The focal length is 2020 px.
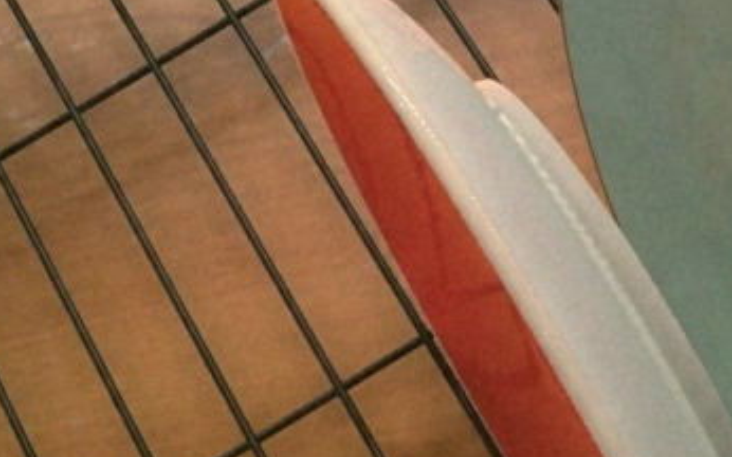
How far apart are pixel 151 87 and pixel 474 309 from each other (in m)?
0.148

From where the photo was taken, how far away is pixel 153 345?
0.570 meters

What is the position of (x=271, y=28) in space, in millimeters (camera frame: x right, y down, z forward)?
(-28, -59, 602)

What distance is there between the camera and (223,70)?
23.63 inches

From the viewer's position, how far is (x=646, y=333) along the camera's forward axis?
13.76 inches

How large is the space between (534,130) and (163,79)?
0.214 metres

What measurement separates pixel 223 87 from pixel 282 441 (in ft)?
0.367

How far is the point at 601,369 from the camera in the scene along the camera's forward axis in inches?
12.47

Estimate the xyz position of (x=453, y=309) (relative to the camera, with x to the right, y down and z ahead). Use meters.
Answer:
(0.022, 0.021, 0.512)

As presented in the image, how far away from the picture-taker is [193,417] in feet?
1.831

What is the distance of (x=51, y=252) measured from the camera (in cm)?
58.9

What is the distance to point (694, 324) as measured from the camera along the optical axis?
0.501m

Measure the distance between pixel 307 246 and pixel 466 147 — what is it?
244 millimetres

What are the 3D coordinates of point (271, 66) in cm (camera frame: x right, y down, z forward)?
(-2.8, -4.8, 59.7)

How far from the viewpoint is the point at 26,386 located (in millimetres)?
574

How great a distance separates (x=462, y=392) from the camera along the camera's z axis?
1.698ft
